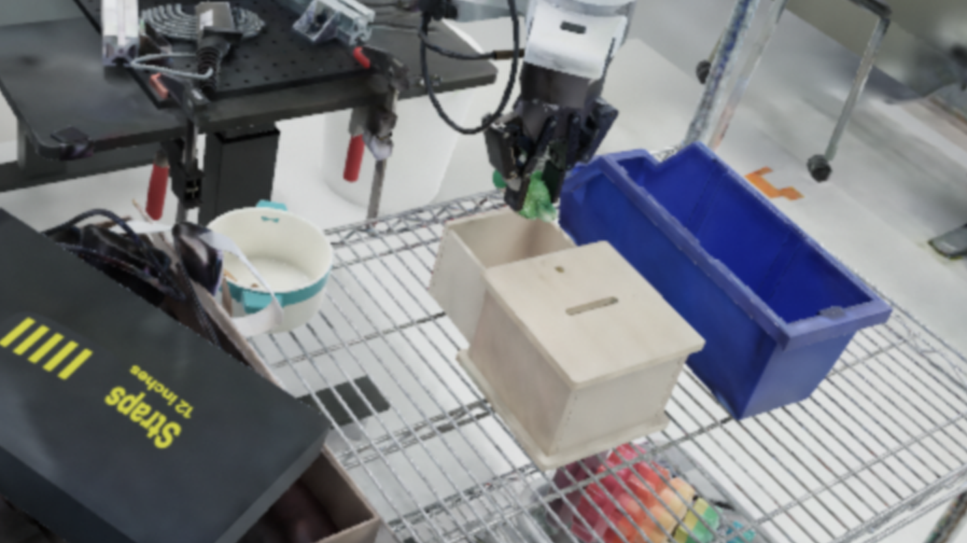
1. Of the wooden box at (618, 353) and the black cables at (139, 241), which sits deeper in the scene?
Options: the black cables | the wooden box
the wooden box
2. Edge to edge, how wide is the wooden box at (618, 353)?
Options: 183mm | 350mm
183mm
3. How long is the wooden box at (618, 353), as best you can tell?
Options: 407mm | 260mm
260mm
